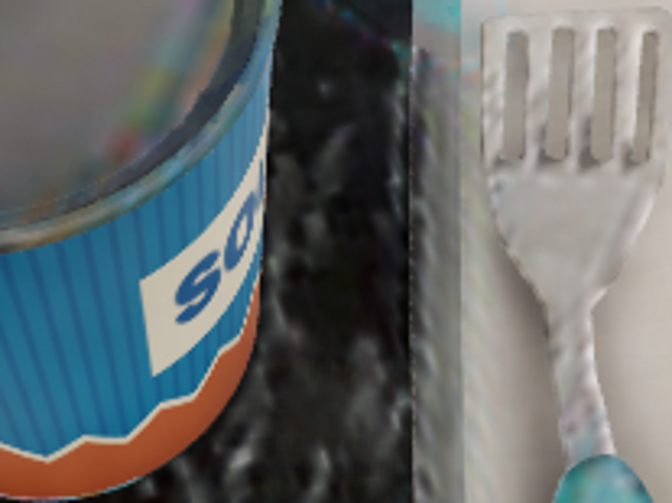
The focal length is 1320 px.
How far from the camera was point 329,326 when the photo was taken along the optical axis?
0.693 ft

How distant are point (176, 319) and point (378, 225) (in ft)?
0.23

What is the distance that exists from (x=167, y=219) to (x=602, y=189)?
11.2cm

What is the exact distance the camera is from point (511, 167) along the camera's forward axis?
0.747 feet

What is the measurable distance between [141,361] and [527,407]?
0.246ft

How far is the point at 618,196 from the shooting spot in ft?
0.74

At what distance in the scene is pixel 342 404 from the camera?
20.6cm

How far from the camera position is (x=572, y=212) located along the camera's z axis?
224 mm

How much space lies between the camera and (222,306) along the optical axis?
169 mm

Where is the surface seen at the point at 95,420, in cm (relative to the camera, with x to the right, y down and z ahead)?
(-3.1, 2.1, 17.0)

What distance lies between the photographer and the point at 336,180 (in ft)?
0.73

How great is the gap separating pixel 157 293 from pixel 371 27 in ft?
0.34

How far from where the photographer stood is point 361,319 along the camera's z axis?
0.21 metres

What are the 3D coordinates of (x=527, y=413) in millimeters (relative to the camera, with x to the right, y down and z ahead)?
(30, 25, 211)
